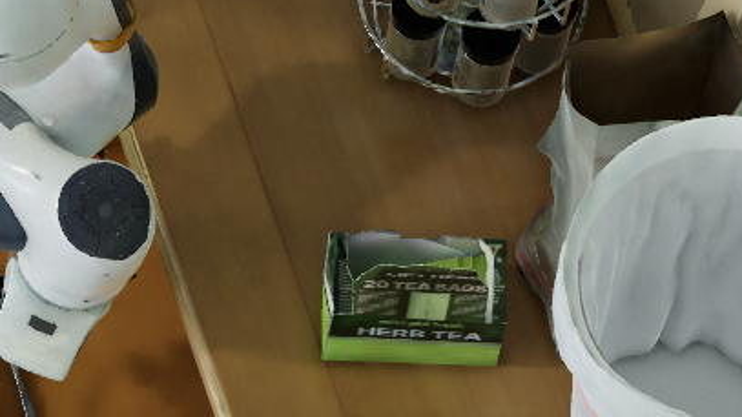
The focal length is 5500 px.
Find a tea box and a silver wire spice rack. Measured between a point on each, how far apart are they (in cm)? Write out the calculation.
Tea box: at (358, 312), depth ≈ 403.6 cm
Silver wire spice rack: at (453, 39), depth ≈ 422.7 cm
Gap in the image plane ≈ 20.9 cm
Depth gap = 422.7 - 403.6 = 19.1 cm
Total distance = √(gap in the image plane² + depth gap²) = √(20.9² + 19.1²) = 28.3 cm
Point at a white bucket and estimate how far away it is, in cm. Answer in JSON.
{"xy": [719, 217], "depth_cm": 398.0}
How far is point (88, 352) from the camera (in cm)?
435.2
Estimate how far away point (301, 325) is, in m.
4.12
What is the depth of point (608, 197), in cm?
386.1
